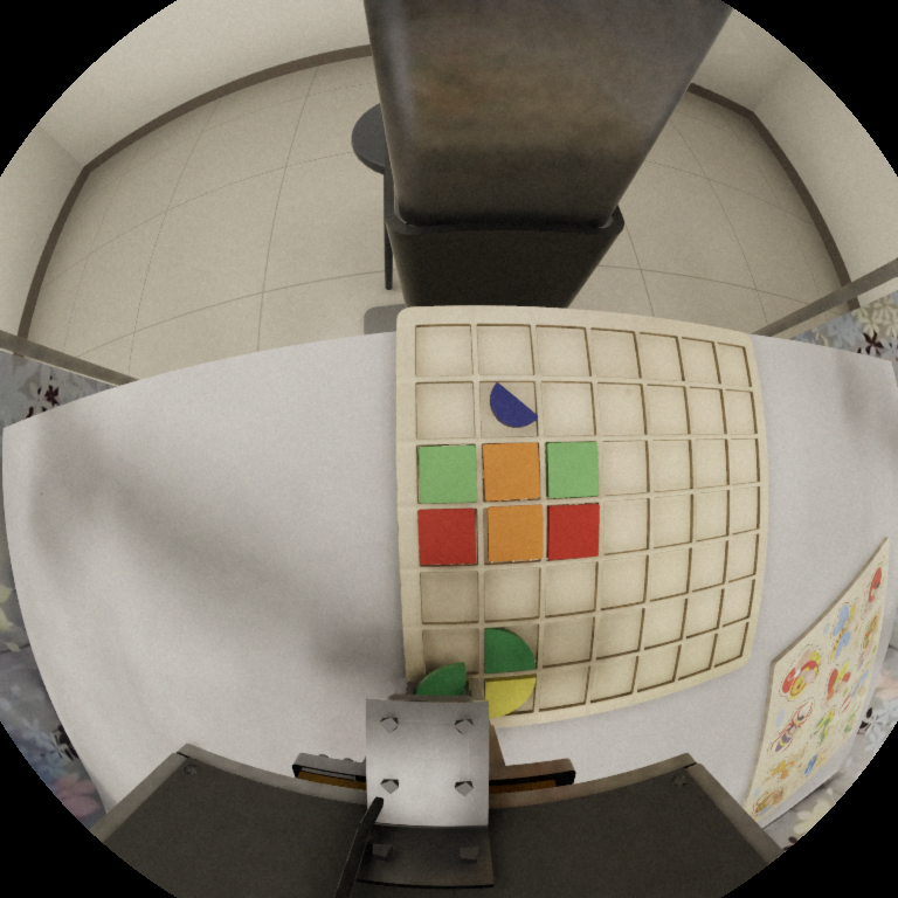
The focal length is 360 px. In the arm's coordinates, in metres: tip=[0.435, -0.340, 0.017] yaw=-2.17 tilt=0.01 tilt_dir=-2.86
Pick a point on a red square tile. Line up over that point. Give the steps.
Red square tile: pixel (577, 519)
Where the gripper would land: (439, 684)
Offset right in the image ≈ 0.065 m
Offset up in the image ≈ 0.084 m
Image right, in the arm's axes = (cos(yaw), sin(yaw)) = (cos(-2.17), sin(-2.17)) = (-0.564, -0.826)
Image up, in the arm's axes = (-sin(yaw), cos(yaw)) = (0.826, -0.564)
Move = offset right * image right + offset up * image up = 0.065 * (-0.564, -0.826) + 0.084 * (0.826, -0.564) = (0.033, -0.101) m
Goal = tip + move = (0.435, -0.340) + (0.033, -0.101) = (0.468, -0.441) m
Distance to move = sqrt(0.033^2 + (-0.101)^2) = 0.106 m
Lined up already (within 0.02 m)? 0.106 >= 0.02, so no
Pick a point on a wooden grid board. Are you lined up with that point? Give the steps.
Wooden grid board: pixel (713, 470)
Where the gripper would land: (439, 684)
Offset right in the image ≈ 0.154 m
Offset up in the image ≈ 0.105 m
Image right, in the arm's axes = (cos(yaw), sin(yaw)) = (cos(-2.17), sin(-2.17)) = (-0.564, -0.826)
Image up, in the arm's axes = (-sin(yaw), cos(yaw)) = (0.826, -0.564)
Move = offset right * image right + offset up * image up = 0.154 * (-0.564, -0.826) + 0.105 * (0.826, -0.564) = (0.000, -0.186) m
Goal = tip + move = (0.435, -0.340) + (0.000, -0.186) = (0.435, -0.526) m
Distance to move = sqrt(0.000^2 + (-0.186)^2) = 0.186 m
Lined up (within 0.02 m)? 0.186 >= 0.02, so no
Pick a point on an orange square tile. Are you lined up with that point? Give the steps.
Orange square tile: pixel (511, 465)
Where the gripper would land: (439, 684)
Offset right in the image ≈ 0.033 m
Offset up in the image ≈ 0.110 m
Image right, in the arm's axes = (cos(yaw), sin(yaw)) = (cos(-2.17), sin(-2.17)) = (-0.564, -0.826)
Image up, in the arm's axes = (-sin(yaw), cos(yaw)) = (0.826, -0.564)
Move = offset right * image right + offset up * image up = 0.033 * (-0.564, -0.826) + 0.110 * (0.826, -0.564) = (0.072, -0.089) m
Goal = tip + move = (0.435, -0.340) + (0.072, -0.089) = (0.507, -0.429) m
Distance to move = sqrt(0.072^2 + (-0.089)^2) = 0.114 m
Lined up (within 0.02 m)? 0.114 >= 0.02, so no
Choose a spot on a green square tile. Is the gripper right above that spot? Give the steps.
Green square tile: pixel (456, 468)
Where the gripper would land: (439, 684)
Offset right in the image ≈ 0.008 m
Offset up in the image ≈ 0.109 m
Image right, in the arm's axes = (cos(yaw), sin(yaw)) = (cos(-2.17), sin(-2.17)) = (-0.564, -0.826)
Image up, in the arm's axes = (-sin(yaw), cos(yaw)) = (0.826, -0.564)
Move = offset right * image right + offset up * image up = 0.008 * (-0.564, -0.826) + 0.109 * (0.826, -0.564) = (0.086, -0.068) m
Goal = tip + move = (0.435, -0.340) + (0.086, -0.068) = (0.521, -0.408) m
Distance to move = sqrt(0.086^2 + (-0.068)^2) = 0.110 m
Lined up (within 0.02 m)? 0.110 >= 0.02, so no
